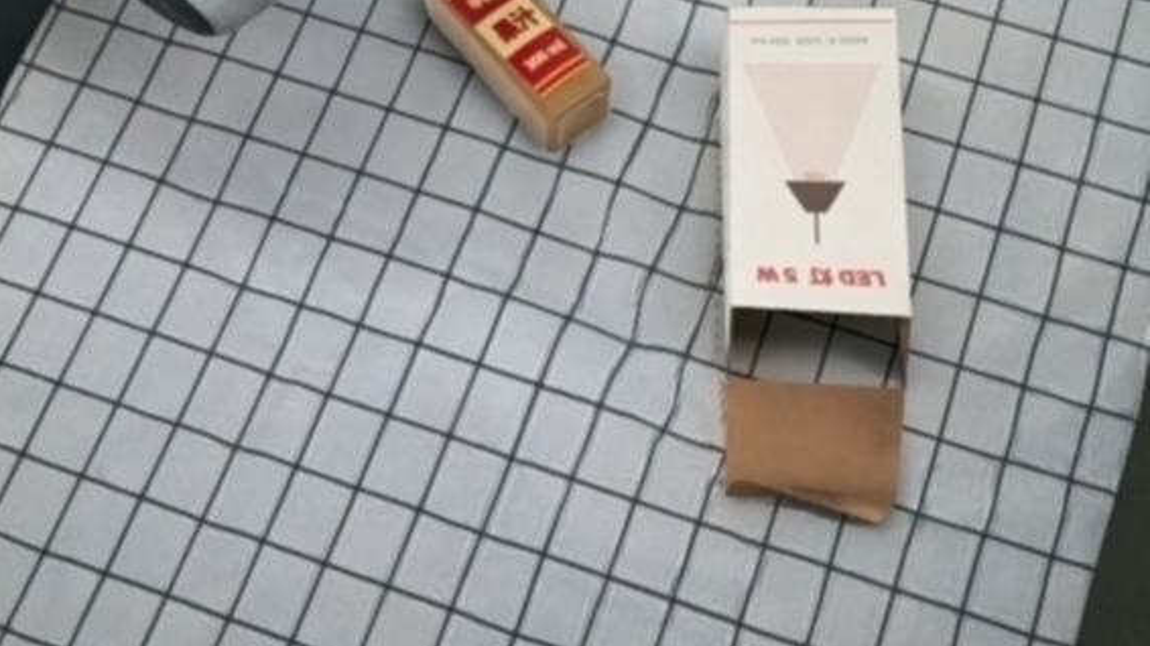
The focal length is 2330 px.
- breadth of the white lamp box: 0.3 feet
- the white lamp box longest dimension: 1.0 feet
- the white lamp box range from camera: 4.3 feet
